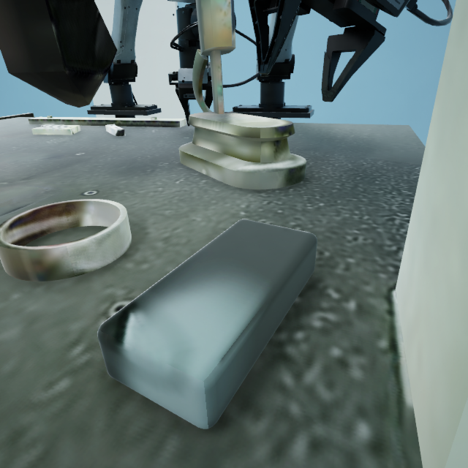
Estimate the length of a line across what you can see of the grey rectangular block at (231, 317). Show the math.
True size ≈ 5.5 cm
Opposite edges: (165, 275), (268, 341)
Size in pixels = √((268 − 165)² + (341 − 275)²) = 122 px
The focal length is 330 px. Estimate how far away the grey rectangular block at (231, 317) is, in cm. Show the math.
Distance from the camera = focal length × true size ÷ size in pixels = 330 × 5.5 ÷ 122 = 14.9 cm
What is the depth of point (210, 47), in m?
0.392
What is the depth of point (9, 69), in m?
0.318
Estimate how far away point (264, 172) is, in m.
0.337
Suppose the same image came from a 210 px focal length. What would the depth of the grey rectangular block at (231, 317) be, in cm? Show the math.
Distance from the camera = focal length × true size ÷ size in pixels = 210 × 5.5 ÷ 122 = 9.5 cm
